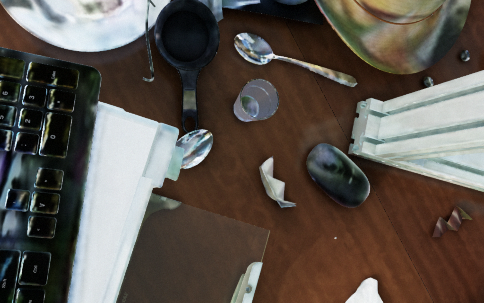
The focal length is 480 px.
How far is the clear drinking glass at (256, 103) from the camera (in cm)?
64.0
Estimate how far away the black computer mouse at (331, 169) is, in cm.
67.3
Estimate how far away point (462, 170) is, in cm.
71.1
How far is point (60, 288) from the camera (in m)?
0.39
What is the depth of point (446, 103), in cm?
55.2
